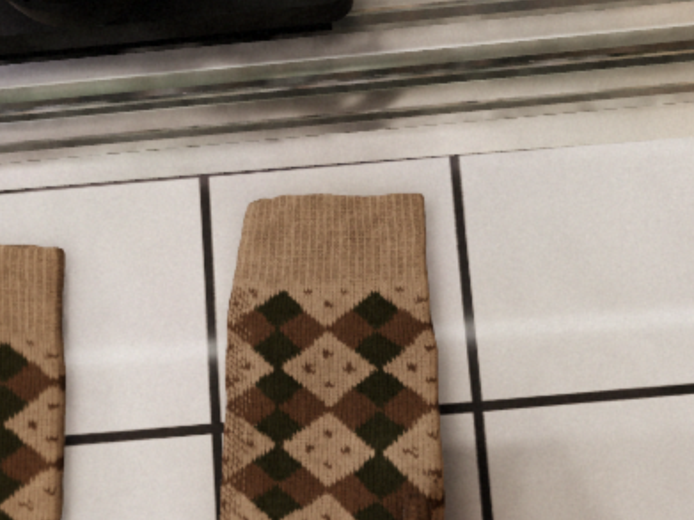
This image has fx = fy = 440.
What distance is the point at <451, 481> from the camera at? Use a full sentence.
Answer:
The distance between the lens and the point at <451, 481> is 15.7 cm.
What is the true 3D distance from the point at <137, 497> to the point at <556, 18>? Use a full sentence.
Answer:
The Euclidean distance from the point at <137, 497> to the point at <556, 18> measures 24.8 cm.
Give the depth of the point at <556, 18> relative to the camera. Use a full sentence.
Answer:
The photo places the point at <556, 18> at a depth of 17.5 cm.
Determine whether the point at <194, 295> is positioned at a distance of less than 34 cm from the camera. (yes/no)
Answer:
Yes
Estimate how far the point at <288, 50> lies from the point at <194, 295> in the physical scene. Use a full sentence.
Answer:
Measured in 3D, the distance from the point at <194, 295> to the point at <288, 50> is 10.5 cm.
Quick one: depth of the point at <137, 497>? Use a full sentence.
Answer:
Along the camera's viewing axis, the point at <137, 497> is 17.4 cm out.
